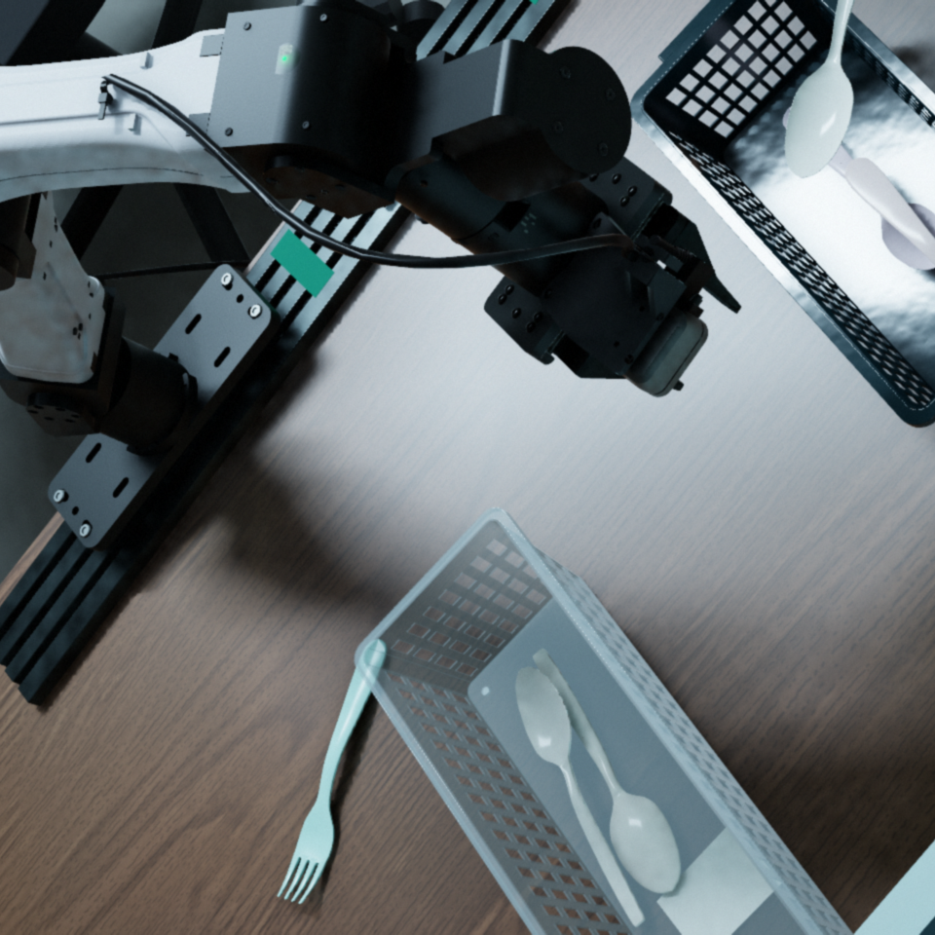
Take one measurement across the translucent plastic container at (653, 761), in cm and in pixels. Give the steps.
Physical span ≈ 13.7 cm
Edge pixels: (485, 863), (683, 711)
Span in the image = √((683 - 485)² + (863 - 711)²) = 250 px
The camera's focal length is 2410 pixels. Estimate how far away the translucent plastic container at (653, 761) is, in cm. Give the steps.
Depth = focal length × physical span / span in the image = 2410 × 13.7 / 250 = 132.1 cm
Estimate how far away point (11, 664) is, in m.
1.623
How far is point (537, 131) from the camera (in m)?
1.035
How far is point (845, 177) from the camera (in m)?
1.368
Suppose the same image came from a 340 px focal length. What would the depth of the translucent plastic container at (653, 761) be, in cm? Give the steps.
Depth = focal length × physical span / span in the image = 340 × 13.7 / 250 = 18.6 cm
